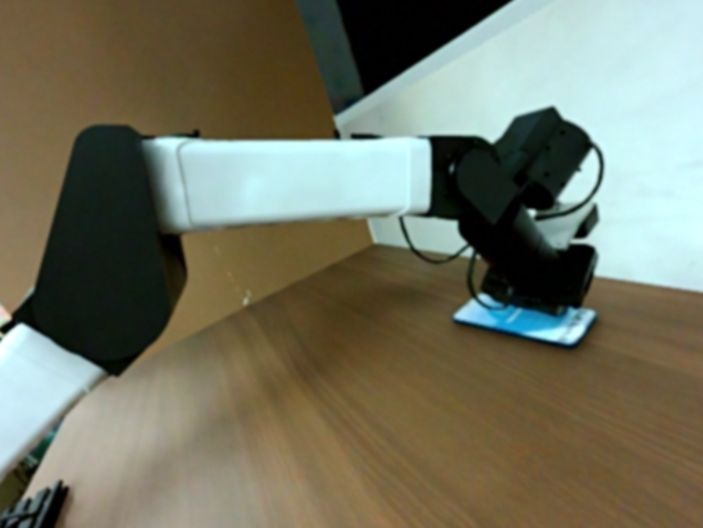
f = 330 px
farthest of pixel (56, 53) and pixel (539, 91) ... pixel (56, 53)
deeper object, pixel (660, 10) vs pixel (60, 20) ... pixel (60, 20)
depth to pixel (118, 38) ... 697 millimetres
